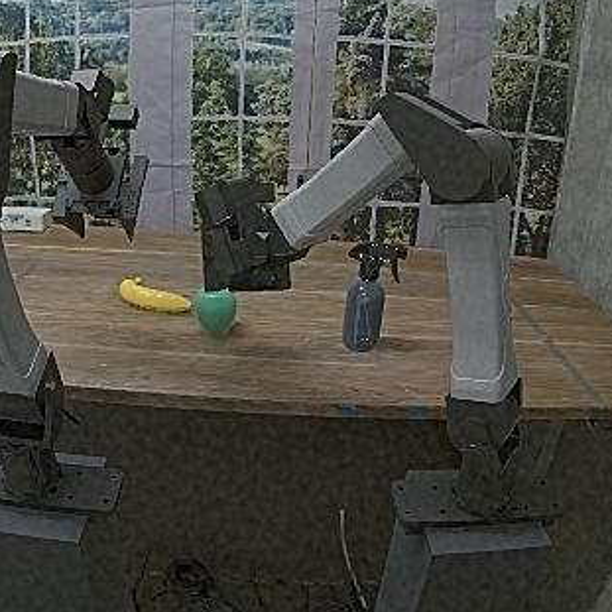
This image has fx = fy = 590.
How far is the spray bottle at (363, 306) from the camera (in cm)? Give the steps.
True size ≈ 11.8 cm
Endpoints: (360, 352), (366, 279)
Size in pixels = √((366 − 360)² + (352 − 279)²) = 73 px
Distance = focal length × true size / size in pixels = 590 × 11.8 / 73 = 95.4 cm
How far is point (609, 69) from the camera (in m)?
1.278
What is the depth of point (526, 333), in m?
1.097
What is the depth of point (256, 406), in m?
0.807
